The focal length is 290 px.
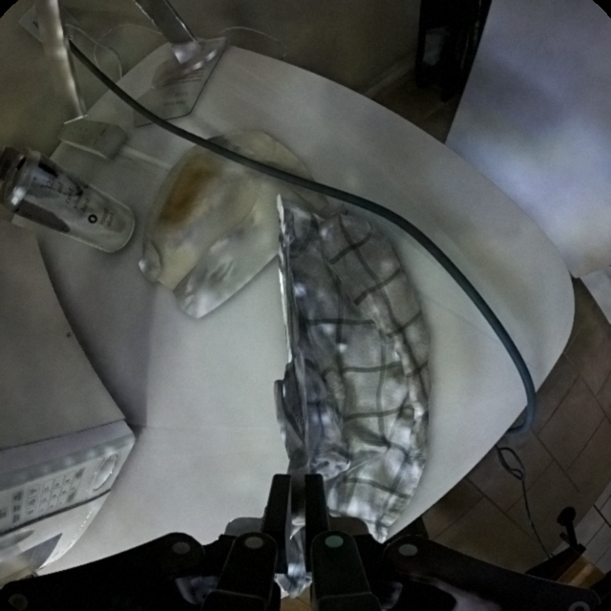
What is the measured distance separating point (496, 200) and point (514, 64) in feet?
2.03

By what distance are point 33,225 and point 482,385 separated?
0.67m

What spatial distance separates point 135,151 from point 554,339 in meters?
0.53

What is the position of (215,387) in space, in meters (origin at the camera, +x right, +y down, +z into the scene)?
(-0.080, 0.072, 0.241)

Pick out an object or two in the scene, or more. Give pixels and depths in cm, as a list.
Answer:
- folding desk lamp (177, 68): 30.6 cm
- cable (349, 199): 23.2 cm
- flat grey sheet (171, 104): 30.2 cm
- silver can (51, 202): 16.6 cm

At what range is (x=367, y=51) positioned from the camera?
2.692 ft

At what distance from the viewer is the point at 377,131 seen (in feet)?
0.81

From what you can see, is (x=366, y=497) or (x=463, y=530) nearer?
(x=366, y=497)

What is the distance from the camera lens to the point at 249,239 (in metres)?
0.25

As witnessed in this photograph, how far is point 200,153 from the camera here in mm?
272

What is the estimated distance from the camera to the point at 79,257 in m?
0.29

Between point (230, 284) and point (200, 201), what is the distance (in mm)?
97

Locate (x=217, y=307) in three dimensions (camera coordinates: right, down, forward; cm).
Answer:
(-7.9, 0.2, 25.0)

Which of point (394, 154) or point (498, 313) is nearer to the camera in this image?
point (498, 313)

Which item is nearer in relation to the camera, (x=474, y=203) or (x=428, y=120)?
(x=474, y=203)

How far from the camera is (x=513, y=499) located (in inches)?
29.98

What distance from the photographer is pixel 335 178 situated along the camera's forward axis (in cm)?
24.8

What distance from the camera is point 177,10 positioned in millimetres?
327
